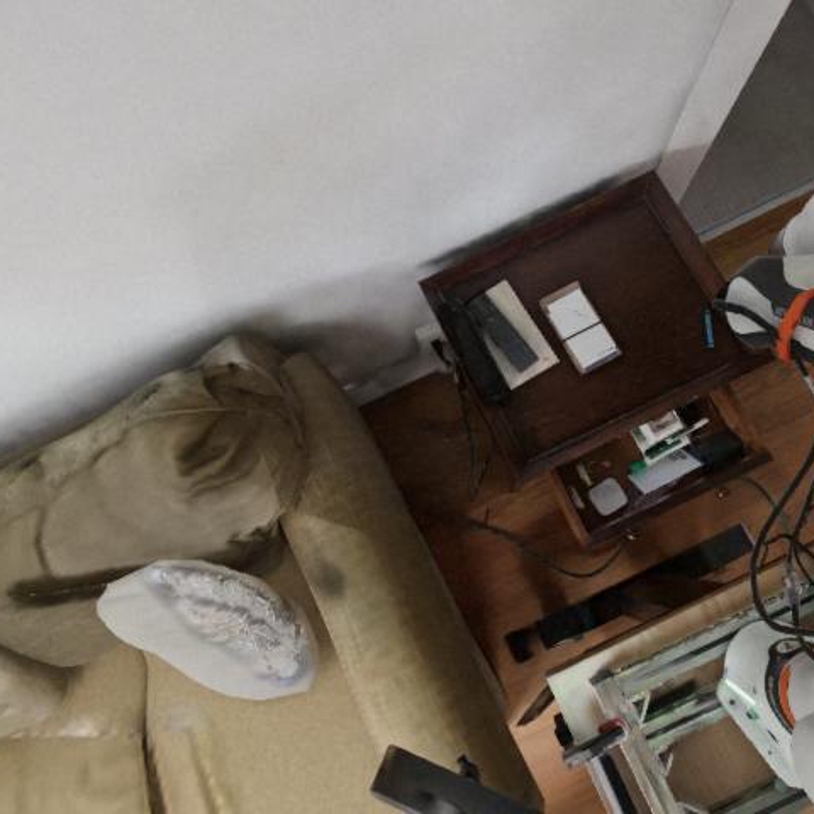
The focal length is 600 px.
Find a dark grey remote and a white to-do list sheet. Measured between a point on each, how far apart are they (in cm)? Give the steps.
Dark grey remote: at (490, 324), depth: about 111.7 cm
White to-do list sheet: at (680, 460), depth: about 114.7 cm
Offset in the image plane: about 44.4 cm
Depth offset = 114.7 - 111.7 = 3.0 cm
Total distance = sqrt(offset in the image plane^2 + depth offset^2) = sqrt(44.4^2 + 3.0^2) = 44.5 cm
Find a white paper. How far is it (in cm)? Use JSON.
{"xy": [574, 314], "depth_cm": 111.3}
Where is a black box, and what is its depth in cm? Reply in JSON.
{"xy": [711, 451], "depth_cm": 112.8}
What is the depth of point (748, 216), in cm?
184.0
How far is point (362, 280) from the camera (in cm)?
112.6
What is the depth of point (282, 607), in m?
1.032
